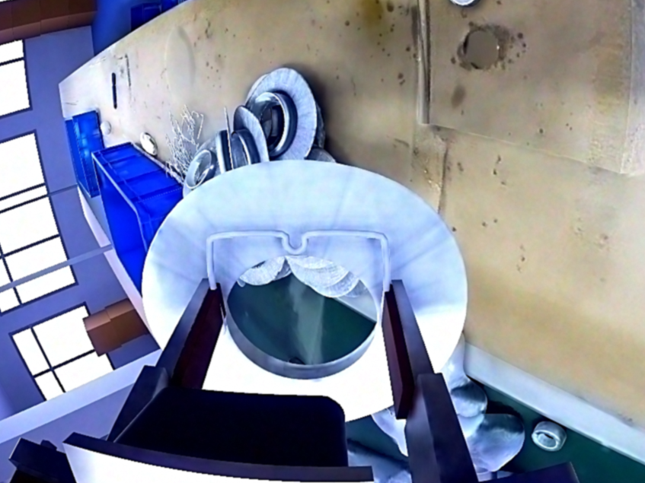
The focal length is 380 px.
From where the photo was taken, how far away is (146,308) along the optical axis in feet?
0.456

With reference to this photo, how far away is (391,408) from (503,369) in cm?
18.0

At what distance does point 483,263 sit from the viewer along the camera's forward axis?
31.1 cm

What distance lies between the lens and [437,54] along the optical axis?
26.0cm

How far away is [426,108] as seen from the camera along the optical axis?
28.9 cm

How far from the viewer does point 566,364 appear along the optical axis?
0.889 feet

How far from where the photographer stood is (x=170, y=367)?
9.3 centimetres

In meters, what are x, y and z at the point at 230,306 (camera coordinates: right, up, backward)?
(-0.210, -0.150, -0.837)

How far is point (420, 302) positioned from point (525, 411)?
0.301 metres

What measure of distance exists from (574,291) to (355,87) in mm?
275

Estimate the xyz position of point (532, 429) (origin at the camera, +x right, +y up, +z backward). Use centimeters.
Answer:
(22.0, -20.0, -32.1)

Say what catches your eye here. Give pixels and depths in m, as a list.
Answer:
- bent white wire (286, 246): 0.116 m

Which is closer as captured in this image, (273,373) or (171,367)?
(171,367)

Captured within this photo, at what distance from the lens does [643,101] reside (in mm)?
165

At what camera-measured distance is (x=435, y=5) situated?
0.242 metres

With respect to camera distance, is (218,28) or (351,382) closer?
(351,382)

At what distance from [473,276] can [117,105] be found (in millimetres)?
1261
